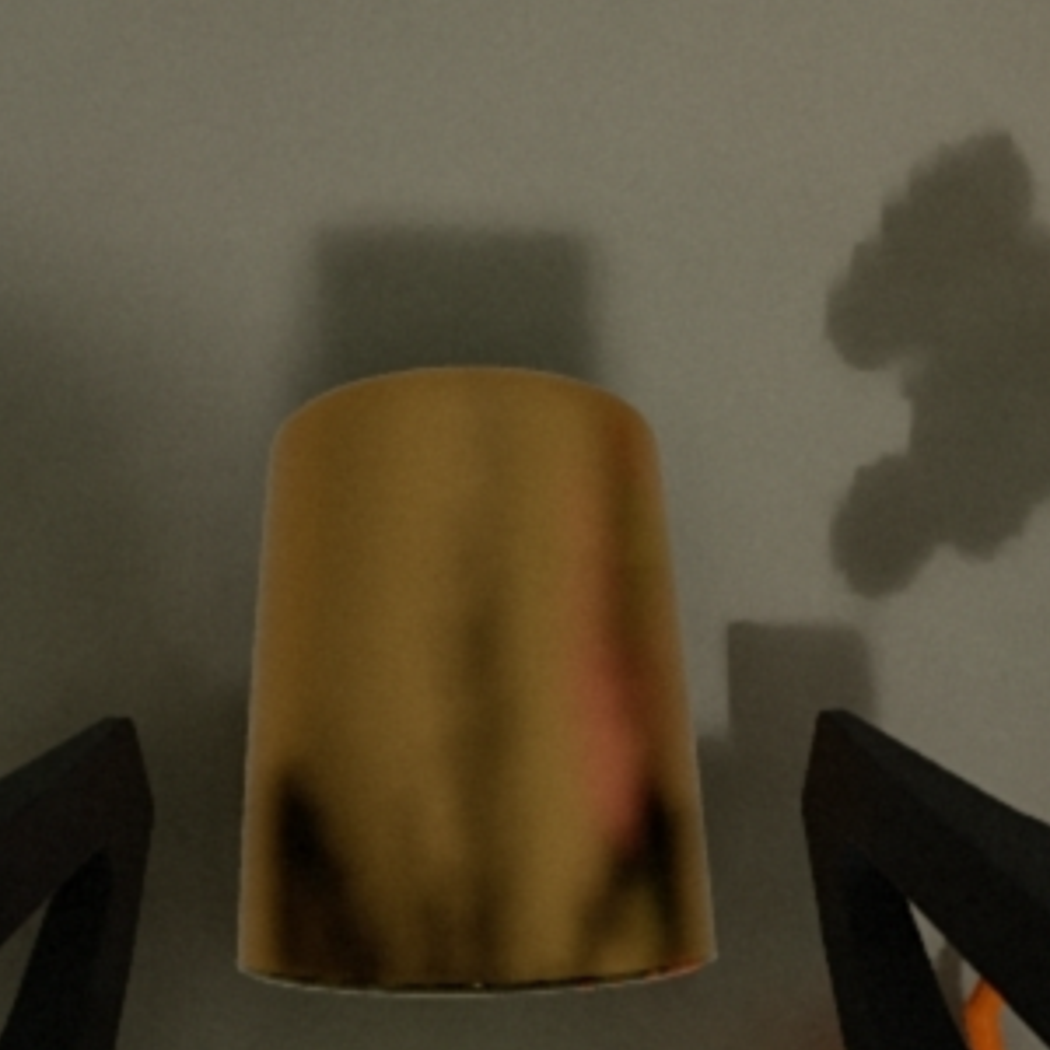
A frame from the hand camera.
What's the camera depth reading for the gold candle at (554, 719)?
The image puts the gold candle at (554, 719) at a depth of 0.100 meters.

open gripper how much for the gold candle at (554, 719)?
The breadth of the gold candle at (554, 719) is about 0.045 meters.

